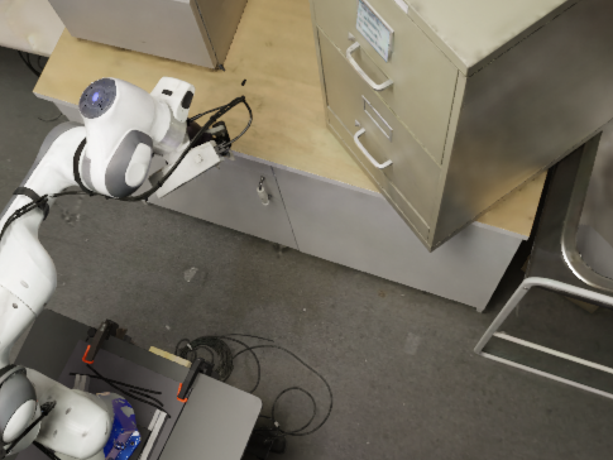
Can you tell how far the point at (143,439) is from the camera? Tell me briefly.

Around 1.74m.

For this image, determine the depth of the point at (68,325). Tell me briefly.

I'd estimate 1.88m.

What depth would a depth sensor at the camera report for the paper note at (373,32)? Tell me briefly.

1.15m or so.

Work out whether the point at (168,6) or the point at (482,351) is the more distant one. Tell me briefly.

The point at (482,351) is more distant.

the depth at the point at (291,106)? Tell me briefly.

Estimated at 1.83m.

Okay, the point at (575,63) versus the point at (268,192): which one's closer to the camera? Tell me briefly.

Looks like the point at (575,63).

